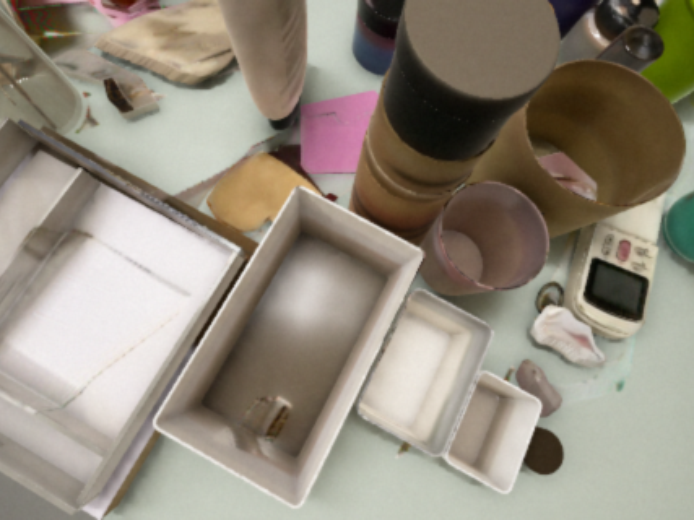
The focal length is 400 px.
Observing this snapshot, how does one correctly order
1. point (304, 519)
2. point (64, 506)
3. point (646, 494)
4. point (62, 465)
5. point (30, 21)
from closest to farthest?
point (64, 506) → point (62, 465) → point (304, 519) → point (646, 494) → point (30, 21)

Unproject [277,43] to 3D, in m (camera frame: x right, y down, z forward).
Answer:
(-0.044, -0.134, 0.245)

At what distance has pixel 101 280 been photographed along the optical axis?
0.947 feet

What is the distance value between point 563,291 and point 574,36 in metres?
0.234

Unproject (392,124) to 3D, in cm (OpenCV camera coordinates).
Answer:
(2.2, -6.8, 20.0)

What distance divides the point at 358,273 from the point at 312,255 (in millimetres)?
41

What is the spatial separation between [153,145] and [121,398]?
0.692 ft

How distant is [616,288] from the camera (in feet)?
1.110

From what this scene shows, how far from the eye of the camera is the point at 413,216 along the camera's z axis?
268mm

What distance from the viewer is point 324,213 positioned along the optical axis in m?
0.285

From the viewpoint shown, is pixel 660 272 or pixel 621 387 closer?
pixel 621 387

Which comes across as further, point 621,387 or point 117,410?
point 621,387

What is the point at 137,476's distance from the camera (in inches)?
11.24

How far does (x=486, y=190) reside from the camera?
287 mm

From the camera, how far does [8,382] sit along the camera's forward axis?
258mm

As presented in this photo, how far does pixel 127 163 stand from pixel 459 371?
1.045 feet

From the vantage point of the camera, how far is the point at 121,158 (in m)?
0.338
